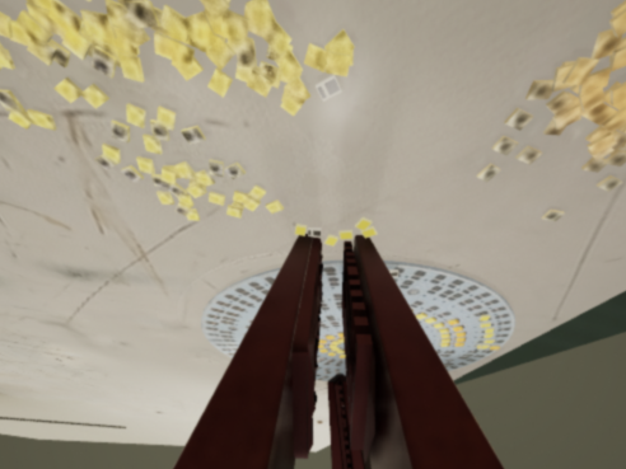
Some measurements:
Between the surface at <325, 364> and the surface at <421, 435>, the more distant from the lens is the surface at <325, 364>.
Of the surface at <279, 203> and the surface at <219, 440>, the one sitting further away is the surface at <279, 203>.
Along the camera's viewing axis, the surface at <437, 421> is 1.0 in out.
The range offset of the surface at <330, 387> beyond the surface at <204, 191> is 3.5 in.
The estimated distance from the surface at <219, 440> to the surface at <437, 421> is 0.8 in.
